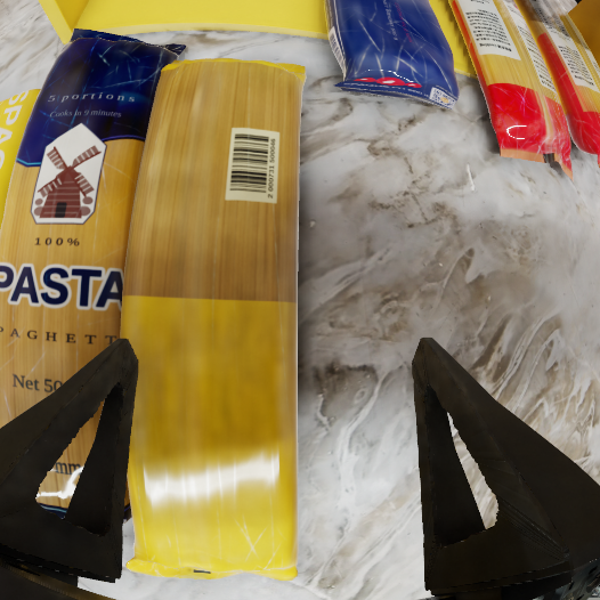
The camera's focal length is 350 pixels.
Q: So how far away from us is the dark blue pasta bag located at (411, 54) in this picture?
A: approx. 14.8cm
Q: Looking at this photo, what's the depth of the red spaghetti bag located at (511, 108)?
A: approx. 17.2cm
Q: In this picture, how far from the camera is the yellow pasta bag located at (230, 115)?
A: approx. 14.8cm
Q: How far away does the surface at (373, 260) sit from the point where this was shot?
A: approx. 17.8cm
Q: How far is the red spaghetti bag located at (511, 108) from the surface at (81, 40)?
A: approx. 26.5cm
